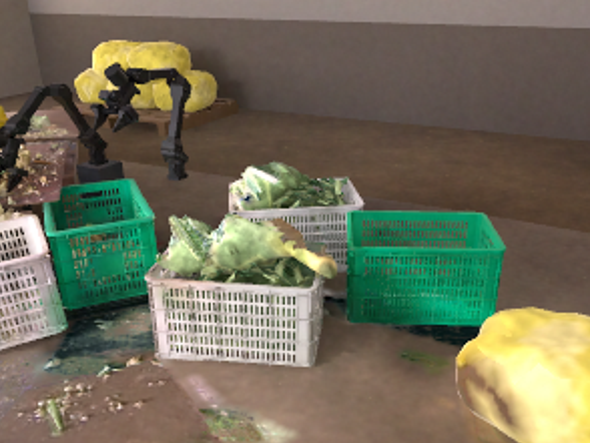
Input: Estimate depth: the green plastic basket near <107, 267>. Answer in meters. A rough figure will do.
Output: 2.1
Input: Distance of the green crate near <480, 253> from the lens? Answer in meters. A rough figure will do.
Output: 1.9
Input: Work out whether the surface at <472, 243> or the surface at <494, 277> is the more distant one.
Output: surface at <472, 243>
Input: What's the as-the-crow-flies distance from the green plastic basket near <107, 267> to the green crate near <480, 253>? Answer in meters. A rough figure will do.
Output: 1.3
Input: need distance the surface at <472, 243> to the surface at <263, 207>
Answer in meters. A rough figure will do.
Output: 0.8
